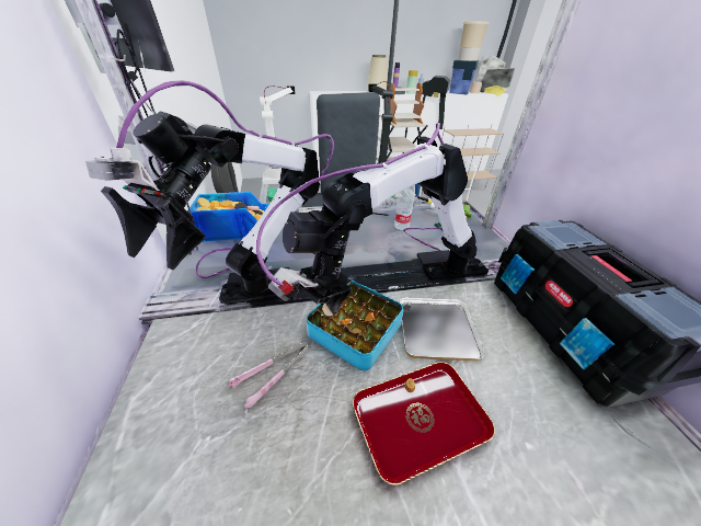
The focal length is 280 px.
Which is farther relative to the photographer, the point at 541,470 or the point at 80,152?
the point at 80,152

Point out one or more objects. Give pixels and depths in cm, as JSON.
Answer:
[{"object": "black toolbox", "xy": [606, 320], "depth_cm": 55.1}, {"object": "square tin lid", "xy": [431, 324], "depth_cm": 74.2}, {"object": "bright blue box", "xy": [337, 345], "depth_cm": 64.0}, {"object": "dark red tray", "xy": [434, 422], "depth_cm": 55.2}]

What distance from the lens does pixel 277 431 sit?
53.7cm

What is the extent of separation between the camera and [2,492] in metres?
0.388

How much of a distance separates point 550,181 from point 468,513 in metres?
0.897

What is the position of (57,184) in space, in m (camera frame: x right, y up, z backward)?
(-0.553, 0.148, -0.535)

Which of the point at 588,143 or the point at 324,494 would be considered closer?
the point at 324,494

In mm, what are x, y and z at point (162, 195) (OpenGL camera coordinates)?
(-291, 104, -438)

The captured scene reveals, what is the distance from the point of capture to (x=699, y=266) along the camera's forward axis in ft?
1.876

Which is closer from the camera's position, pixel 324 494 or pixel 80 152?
pixel 324 494

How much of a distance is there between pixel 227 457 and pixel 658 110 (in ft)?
3.661

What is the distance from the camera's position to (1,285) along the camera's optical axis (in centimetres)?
41.1

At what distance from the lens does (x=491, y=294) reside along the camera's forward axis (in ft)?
2.753

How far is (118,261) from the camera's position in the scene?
0.698 metres

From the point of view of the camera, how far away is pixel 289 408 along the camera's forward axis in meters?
0.570

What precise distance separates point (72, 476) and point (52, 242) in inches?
16.49

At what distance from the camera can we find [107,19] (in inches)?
25.57

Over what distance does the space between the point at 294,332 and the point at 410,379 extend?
11.85 inches
